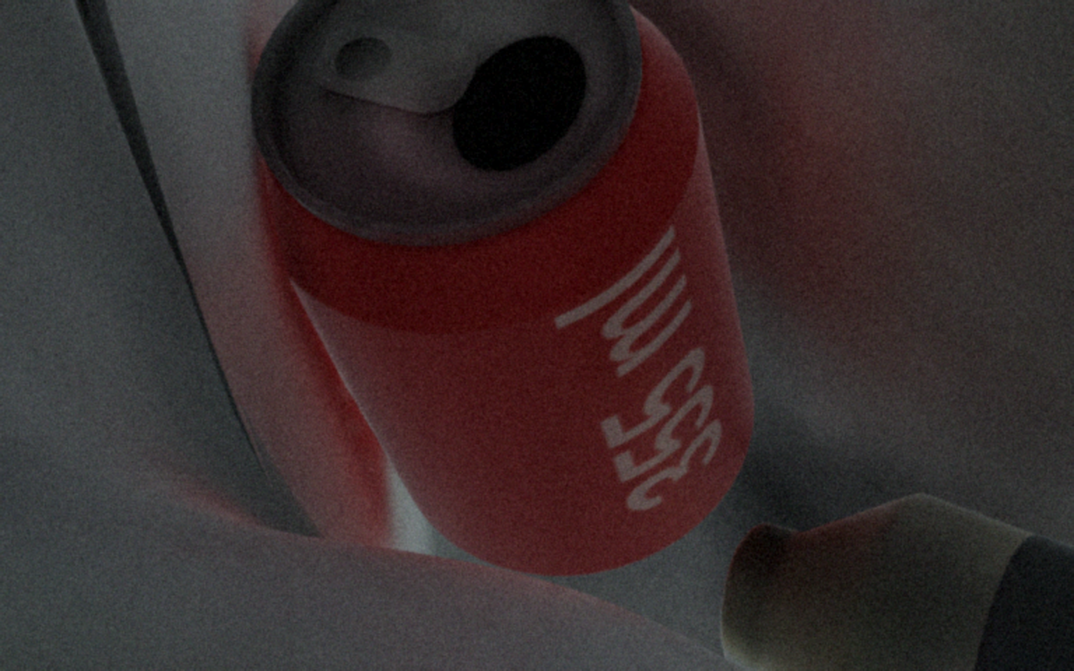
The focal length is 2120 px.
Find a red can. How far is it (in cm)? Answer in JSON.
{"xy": [470, 333], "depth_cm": 28.5}
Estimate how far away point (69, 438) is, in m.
0.190
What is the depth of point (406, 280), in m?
0.280
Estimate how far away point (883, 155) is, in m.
0.327
